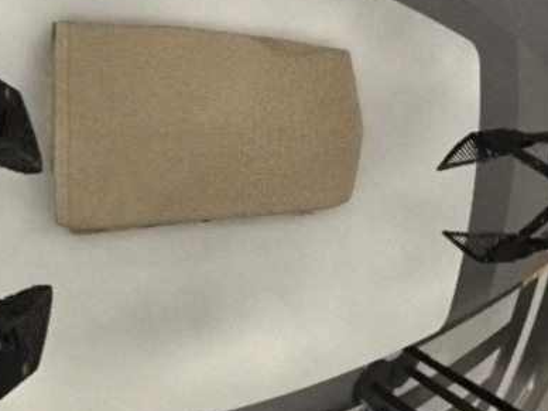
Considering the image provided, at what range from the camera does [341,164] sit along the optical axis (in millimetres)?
436

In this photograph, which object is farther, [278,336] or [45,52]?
[278,336]

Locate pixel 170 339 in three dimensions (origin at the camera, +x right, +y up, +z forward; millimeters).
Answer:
(-114, -156, 403)

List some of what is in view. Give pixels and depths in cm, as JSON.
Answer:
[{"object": "beige towel", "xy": [246, 153], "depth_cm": 36.6}]

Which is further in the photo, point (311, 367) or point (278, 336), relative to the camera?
point (311, 367)

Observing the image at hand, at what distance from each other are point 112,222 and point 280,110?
0.199 metres

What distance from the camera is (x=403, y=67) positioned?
1.749ft

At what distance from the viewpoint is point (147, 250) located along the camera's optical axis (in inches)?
14.46

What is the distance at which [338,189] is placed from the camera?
44.6cm

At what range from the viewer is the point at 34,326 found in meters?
0.132

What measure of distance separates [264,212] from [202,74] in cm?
15.6

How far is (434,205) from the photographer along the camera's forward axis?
2.093ft

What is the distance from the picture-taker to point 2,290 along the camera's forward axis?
28.9 centimetres

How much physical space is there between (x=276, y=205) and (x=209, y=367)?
22.3cm

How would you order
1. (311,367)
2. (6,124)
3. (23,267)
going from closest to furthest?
(6,124) → (23,267) → (311,367)

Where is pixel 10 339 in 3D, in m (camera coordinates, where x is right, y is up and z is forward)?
(-0.094, -0.051, 0.108)

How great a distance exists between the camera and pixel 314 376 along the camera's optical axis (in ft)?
1.824

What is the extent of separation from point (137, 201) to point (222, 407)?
32.9 cm
